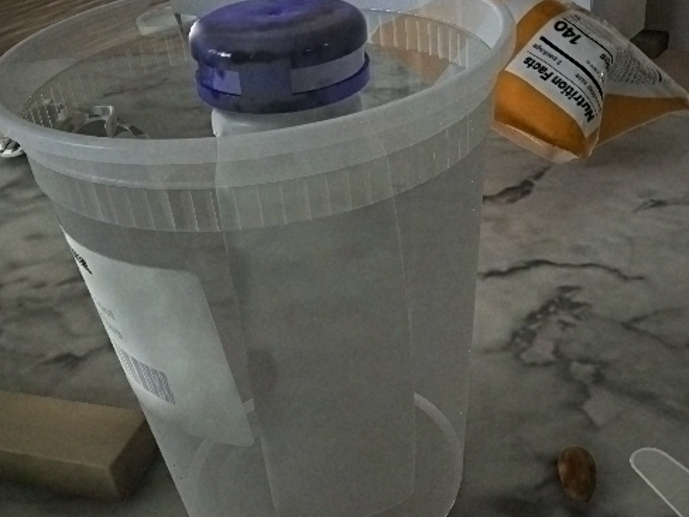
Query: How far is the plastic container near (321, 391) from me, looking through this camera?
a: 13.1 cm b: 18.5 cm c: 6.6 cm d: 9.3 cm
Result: b
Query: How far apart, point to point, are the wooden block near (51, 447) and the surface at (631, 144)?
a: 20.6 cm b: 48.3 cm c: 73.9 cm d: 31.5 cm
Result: d
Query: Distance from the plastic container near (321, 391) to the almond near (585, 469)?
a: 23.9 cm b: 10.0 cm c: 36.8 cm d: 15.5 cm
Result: b
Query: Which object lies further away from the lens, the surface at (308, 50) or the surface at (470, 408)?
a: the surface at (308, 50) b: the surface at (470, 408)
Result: b
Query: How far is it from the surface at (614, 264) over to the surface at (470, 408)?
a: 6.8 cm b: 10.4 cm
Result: b
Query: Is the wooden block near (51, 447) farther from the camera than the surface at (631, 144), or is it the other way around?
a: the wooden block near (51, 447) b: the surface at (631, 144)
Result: b
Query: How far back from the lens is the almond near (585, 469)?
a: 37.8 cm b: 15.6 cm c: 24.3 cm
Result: c
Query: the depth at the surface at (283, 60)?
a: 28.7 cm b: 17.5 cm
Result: b
